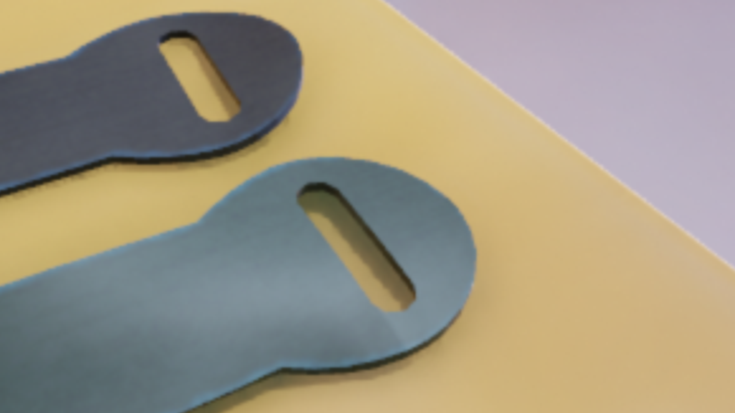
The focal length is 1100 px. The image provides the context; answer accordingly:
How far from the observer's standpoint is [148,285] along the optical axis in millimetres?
113

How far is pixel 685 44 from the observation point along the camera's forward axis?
985 millimetres

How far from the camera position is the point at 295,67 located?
141 millimetres

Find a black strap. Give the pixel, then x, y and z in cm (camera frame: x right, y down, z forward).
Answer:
(26, 143), at (-4.1, -0.8, 13.0)

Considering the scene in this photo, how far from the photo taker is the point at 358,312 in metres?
0.115

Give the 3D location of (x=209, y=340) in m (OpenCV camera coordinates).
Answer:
(-0.016, 0.013, 0.111)

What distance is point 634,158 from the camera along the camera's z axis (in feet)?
2.889

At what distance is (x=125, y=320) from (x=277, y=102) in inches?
1.52

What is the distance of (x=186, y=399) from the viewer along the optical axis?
10.7 centimetres

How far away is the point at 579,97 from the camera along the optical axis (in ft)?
3.041

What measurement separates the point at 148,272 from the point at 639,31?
3.064ft

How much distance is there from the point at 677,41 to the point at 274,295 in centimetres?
93.0

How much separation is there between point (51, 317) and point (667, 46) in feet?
3.064

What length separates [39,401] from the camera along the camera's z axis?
104 mm

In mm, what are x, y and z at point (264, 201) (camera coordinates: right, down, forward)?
(-12, -1, 124)
